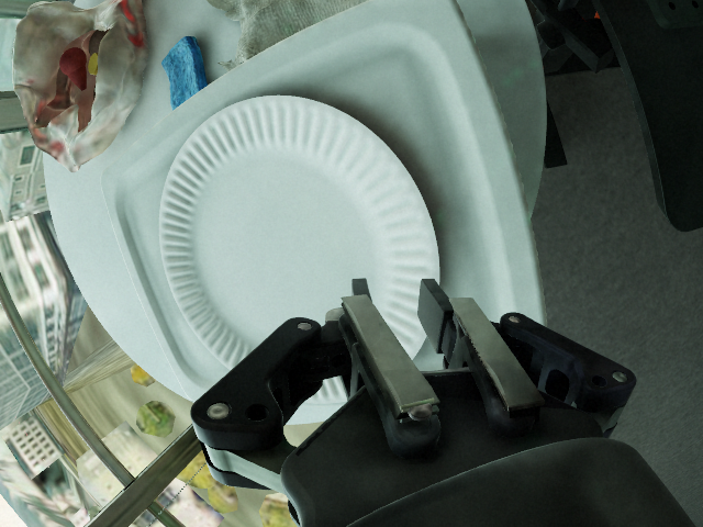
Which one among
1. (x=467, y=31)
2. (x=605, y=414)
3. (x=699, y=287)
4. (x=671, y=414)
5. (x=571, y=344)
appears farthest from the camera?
(x=671, y=414)

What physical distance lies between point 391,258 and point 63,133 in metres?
0.600

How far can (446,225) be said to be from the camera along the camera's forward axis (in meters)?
0.195

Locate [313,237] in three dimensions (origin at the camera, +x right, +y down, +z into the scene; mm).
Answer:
(-25, -17, 225)

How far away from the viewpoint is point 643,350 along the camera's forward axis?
0.942 meters

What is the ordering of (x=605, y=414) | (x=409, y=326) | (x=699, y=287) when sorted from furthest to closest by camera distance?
(x=699, y=287)
(x=409, y=326)
(x=605, y=414)

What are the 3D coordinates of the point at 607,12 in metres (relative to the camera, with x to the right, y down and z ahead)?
(0.177, -0.174, 0.149)

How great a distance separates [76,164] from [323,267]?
1.580 ft

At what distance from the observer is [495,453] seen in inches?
2.64

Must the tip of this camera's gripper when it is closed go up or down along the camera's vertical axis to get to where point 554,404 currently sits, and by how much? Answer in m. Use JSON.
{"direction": "down", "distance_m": 0.023}

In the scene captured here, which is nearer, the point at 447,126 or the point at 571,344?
the point at 571,344

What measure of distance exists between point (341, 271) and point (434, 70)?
5.35 inches

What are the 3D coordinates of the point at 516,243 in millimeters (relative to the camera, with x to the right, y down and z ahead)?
(92, -11, 179)

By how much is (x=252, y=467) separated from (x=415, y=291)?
0.491 feet

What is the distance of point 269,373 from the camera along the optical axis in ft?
0.304

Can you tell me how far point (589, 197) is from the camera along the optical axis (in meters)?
0.892

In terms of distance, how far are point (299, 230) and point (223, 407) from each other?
6.34 inches

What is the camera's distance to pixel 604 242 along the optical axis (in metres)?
0.910

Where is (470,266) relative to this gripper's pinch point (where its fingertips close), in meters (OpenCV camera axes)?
(0.050, -0.015, 0.025)

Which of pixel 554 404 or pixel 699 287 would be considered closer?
pixel 554 404

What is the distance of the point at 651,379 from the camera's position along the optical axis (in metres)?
0.949

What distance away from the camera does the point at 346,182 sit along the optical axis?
205 millimetres

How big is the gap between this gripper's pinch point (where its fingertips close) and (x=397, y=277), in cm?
4.0

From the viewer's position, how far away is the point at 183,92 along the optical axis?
0.390 meters

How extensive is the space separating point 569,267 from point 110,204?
1.174 m

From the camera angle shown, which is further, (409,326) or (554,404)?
(409,326)

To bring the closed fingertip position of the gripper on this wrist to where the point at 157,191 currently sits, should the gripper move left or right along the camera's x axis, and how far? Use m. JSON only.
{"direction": "left", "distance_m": 0.188}
